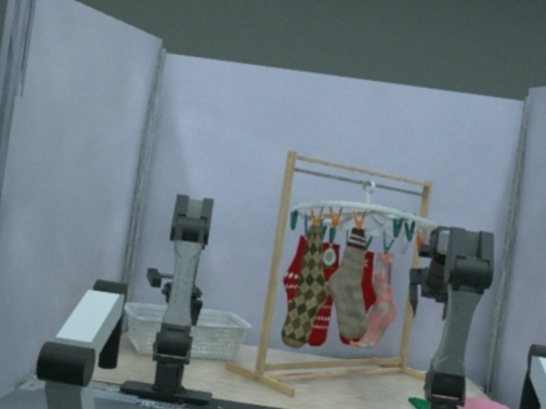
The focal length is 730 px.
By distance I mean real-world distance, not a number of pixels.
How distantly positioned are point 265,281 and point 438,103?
816 millimetres

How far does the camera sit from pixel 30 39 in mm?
1470

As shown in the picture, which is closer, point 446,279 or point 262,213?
point 446,279

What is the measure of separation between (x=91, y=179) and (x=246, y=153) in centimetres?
63.1

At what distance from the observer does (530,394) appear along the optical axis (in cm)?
102.2

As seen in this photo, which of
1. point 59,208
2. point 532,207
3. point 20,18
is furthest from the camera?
point 532,207

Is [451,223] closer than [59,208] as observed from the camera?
No

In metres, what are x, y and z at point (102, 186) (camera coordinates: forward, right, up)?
(2.044, -0.479, 0.050)

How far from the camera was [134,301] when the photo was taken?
2.424 metres

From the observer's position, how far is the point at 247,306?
2409 millimetres

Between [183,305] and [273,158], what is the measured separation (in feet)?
2.895

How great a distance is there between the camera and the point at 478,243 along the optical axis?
1577mm

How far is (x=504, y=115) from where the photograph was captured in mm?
2385

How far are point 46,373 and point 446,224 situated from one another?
5.756ft

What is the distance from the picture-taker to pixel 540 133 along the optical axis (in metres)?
2.226

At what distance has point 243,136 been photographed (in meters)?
2.418

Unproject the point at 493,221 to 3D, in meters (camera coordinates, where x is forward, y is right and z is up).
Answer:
(2.381, 0.720, -0.055)
